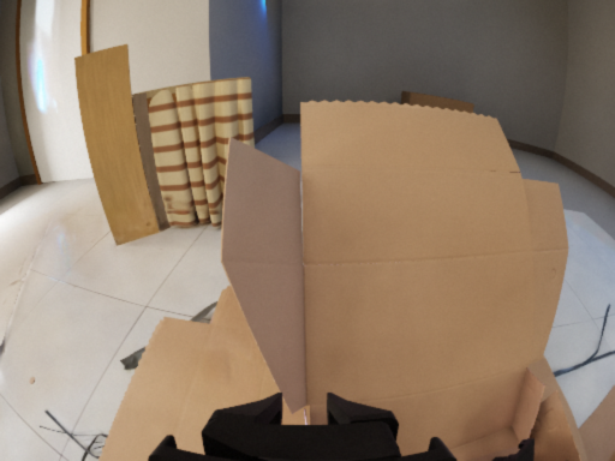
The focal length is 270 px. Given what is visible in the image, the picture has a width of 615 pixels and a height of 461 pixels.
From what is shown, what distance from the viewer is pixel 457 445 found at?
0.23 meters

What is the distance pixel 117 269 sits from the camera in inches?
25.49

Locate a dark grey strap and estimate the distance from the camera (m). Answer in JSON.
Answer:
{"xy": [559, 373], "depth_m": 0.325}

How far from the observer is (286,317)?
0.766ft

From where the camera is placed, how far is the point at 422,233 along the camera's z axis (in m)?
0.27

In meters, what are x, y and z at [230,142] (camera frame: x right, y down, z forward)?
(-0.062, -0.071, 0.203)

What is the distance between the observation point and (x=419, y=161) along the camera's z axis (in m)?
0.29

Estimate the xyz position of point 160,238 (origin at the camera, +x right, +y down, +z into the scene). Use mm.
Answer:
(-484, 26, 794)

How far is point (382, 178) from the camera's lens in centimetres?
28.2

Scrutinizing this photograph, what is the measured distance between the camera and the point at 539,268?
0.25m

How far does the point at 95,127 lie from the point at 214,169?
40.2 cm

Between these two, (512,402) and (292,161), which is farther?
(292,161)

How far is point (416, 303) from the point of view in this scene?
0.847 feet

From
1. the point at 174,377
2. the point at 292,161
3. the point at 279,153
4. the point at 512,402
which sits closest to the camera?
the point at 512,402

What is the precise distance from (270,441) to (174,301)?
0.58 meters

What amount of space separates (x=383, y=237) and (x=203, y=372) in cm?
31.4

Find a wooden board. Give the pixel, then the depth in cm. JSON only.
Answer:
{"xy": [106, 121], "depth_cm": 57.7}

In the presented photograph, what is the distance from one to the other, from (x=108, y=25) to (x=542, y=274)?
1.96 metres

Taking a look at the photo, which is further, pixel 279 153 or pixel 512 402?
pixel 279 153
